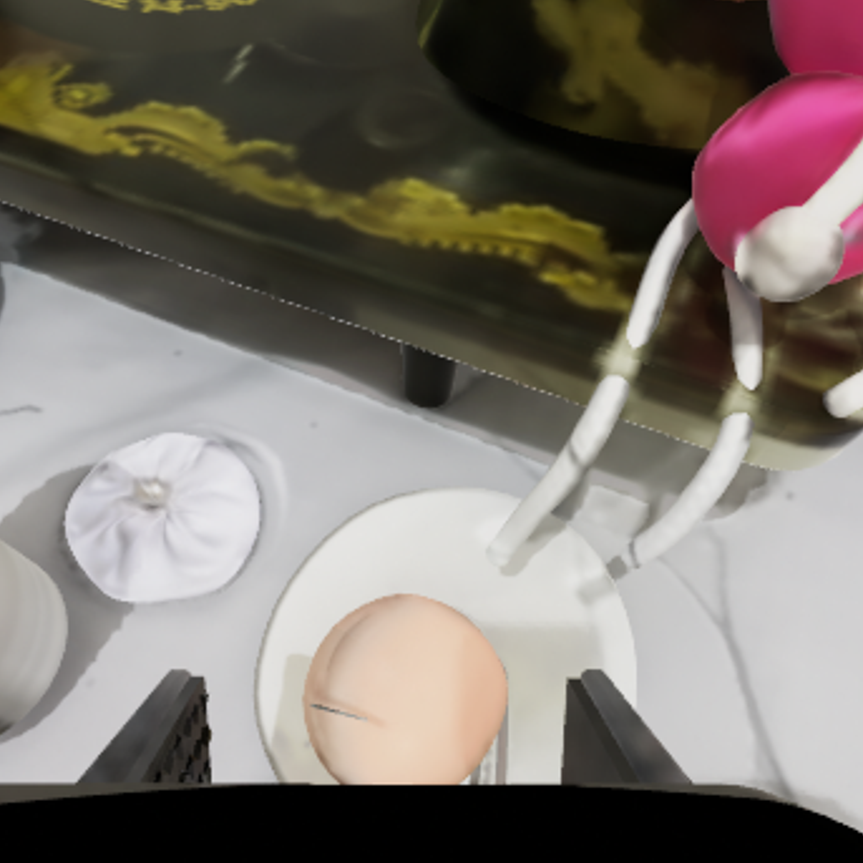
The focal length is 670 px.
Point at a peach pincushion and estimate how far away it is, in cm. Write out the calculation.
Pixel: (428, 725)
Opposite edges: (305, 689), (508, 689)
Size in the image = 508 - 305 = 203 px
Physical size ≈ 4.4 cm
Depth = focal length · physical size / size in the image = 670 · 4.4 / 203 = 14.5 cm
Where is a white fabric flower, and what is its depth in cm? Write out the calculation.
Pixel: (169, 506)
Opposite edges: (65, 518), (259, 518)
Size in the image = 259 - 65 = 194 px
Physical size ≈ 5.0 cm
Depth = focal length · physical size / size in the image = 670 · 5.0 / 194 = 17.3 cm
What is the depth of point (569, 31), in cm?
12.8
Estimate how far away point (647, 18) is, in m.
0.12
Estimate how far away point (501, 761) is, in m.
0.15
